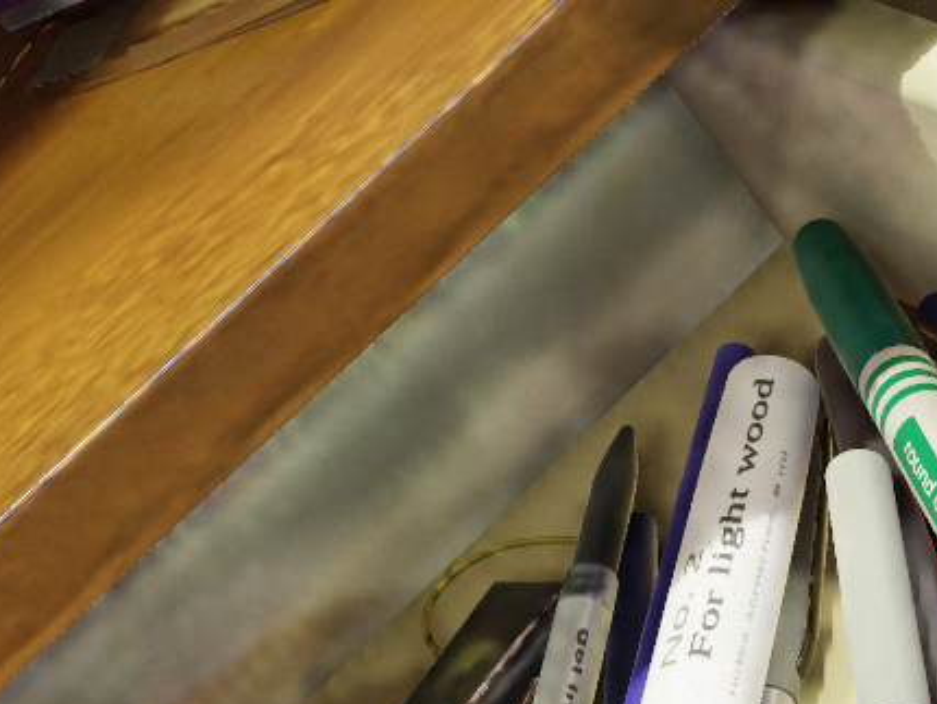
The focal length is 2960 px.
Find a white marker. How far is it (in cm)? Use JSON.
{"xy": [741, 487], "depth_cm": 44.7}
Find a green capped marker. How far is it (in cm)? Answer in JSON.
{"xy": [925, 402], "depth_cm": 43.1}
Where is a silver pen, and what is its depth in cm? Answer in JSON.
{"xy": [558, 700], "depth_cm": 45.1}
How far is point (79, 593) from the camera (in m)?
0.38
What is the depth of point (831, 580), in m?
0.46
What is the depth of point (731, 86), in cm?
48.2
